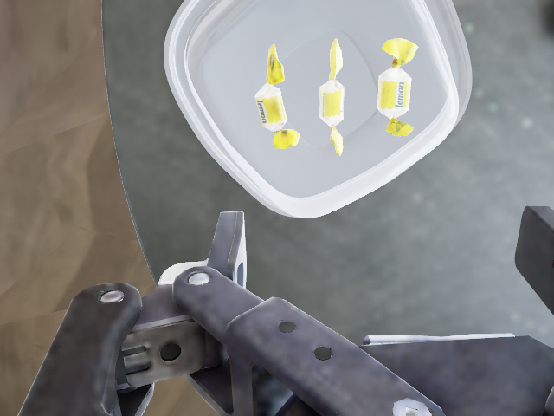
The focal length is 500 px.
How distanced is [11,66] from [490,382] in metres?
1.18

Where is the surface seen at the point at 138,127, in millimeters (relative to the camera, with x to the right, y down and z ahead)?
(-95, -55, 342)

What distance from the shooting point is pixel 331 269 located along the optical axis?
1.274ft

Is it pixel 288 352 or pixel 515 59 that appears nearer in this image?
pixel 288 352

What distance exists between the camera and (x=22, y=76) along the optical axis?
105.5 cm

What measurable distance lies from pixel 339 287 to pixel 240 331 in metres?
0.31

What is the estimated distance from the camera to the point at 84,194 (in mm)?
1160

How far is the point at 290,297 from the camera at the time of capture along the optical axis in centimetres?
39.9

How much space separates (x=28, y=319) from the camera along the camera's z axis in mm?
1298

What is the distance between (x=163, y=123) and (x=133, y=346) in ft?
0.84

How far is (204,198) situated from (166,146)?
4.6 cm

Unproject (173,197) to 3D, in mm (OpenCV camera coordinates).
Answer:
(-75, -8, 363)

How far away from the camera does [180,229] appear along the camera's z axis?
373 mm

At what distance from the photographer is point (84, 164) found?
44.54 inches

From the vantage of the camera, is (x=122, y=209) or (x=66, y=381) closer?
(x=66, y=381)

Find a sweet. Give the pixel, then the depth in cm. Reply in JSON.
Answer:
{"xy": [333, 113], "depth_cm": 26.5}

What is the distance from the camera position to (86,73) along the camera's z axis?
3.451 feet

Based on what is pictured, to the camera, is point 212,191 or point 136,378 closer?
point 136,378
